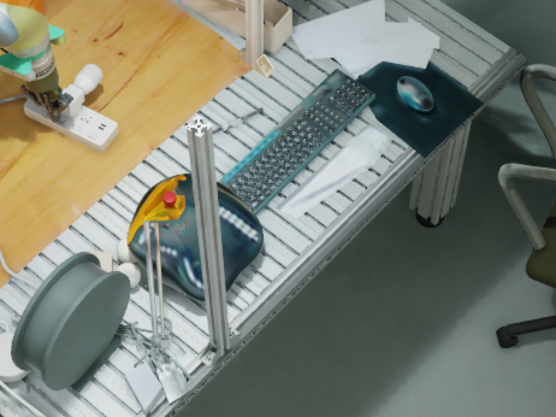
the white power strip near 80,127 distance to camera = 3.42m
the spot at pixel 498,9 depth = 4.63m
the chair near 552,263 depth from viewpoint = 3.64m
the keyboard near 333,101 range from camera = 3.49m
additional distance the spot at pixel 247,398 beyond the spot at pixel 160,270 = 0.87m
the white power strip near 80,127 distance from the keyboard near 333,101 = 0.57m
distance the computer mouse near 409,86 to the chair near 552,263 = 0.55m
